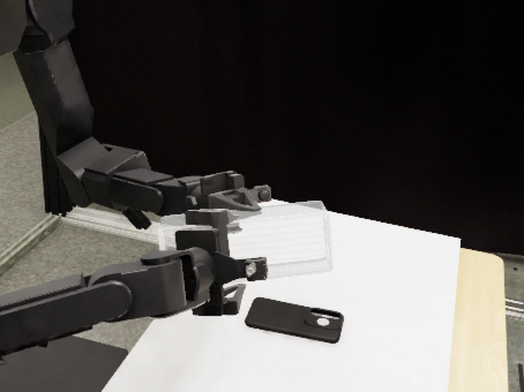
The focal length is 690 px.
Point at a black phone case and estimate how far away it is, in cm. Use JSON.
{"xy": [271, 313], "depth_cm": 118.5}
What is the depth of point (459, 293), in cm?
135.3
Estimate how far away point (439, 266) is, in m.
1.391
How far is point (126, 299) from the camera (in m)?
0.791
